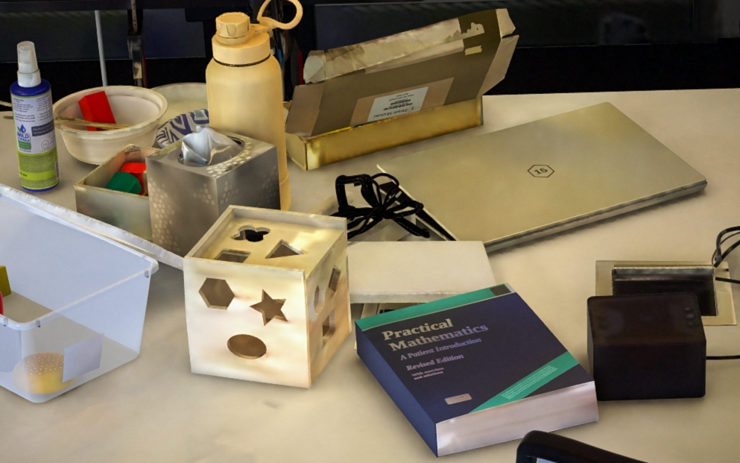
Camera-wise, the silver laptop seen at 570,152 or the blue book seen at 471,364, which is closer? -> The blue book
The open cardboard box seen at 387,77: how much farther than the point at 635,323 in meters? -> ~0.49 m
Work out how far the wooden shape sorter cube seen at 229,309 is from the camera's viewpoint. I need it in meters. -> ~2.85 m
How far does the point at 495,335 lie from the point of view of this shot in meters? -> ~2.85 m
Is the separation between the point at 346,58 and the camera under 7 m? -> Yes
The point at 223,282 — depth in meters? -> ~2.95 m
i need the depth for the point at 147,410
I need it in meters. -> ~2.84 m
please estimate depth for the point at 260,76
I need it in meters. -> ~3.15 m
